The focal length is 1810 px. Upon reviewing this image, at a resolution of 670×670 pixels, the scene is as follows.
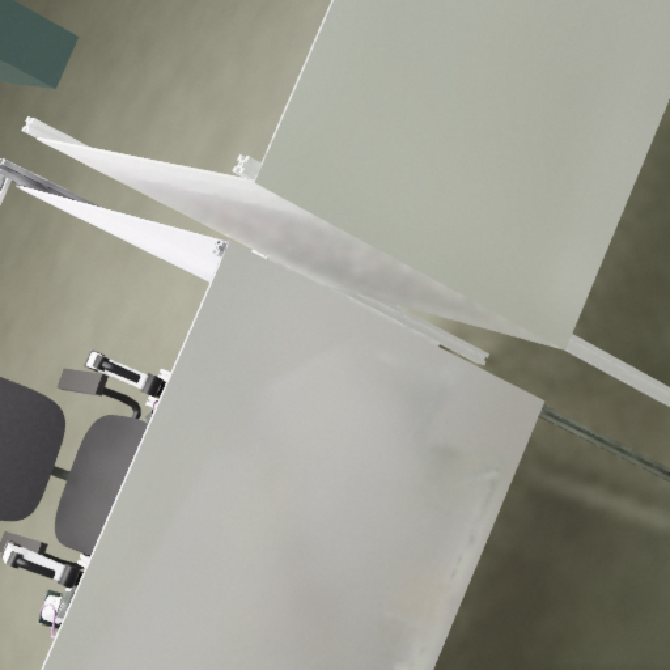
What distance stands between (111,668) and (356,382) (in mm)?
816

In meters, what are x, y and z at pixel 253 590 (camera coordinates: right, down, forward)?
(-0.179, 0.560, 3.966)

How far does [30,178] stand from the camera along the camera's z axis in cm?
461.9

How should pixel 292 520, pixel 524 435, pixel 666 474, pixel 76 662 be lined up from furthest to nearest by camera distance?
pixel 666 474 > pixel 524 435 > pixel 292 520 > pixel 76 662

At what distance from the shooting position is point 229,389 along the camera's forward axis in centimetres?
383.8

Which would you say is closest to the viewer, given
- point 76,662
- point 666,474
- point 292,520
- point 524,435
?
point 76,662

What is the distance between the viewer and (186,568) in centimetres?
385.8

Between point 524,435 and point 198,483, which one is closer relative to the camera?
point 198,483

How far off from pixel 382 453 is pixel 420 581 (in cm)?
34.6

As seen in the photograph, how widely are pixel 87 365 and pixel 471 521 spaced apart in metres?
1.58

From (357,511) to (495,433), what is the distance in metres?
0.41

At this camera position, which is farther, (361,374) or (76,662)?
(361,374)

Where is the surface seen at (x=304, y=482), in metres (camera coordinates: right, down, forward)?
(-0.068, 0.324, 3.991)

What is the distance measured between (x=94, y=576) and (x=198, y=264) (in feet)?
3.61

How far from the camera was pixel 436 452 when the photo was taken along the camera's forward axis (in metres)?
4.19

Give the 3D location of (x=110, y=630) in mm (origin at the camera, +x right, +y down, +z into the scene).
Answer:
(-468, 615, 3779)

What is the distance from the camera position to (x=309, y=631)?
4.07 metres

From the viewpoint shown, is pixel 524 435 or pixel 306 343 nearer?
pixel 306 343

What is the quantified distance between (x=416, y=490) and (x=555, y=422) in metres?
0.43

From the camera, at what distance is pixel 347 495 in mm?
4065

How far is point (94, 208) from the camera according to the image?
14.016 ft

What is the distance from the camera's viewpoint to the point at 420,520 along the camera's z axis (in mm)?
4197

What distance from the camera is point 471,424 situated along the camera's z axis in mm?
4233
